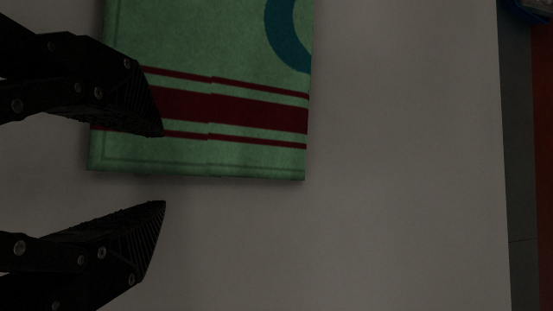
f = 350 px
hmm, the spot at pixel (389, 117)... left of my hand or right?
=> The answer is right.
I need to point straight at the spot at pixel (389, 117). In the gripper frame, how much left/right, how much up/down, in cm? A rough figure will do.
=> Move the gripper 16cm to the right and 4cm up.
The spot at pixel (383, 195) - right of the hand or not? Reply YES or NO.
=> YES
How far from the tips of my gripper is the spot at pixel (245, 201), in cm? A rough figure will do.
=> Roughly 7cm.
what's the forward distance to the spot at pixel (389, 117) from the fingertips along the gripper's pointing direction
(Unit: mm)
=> Roughly 129mm.
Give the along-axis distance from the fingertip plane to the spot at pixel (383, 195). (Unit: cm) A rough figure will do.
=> 12cm or so.
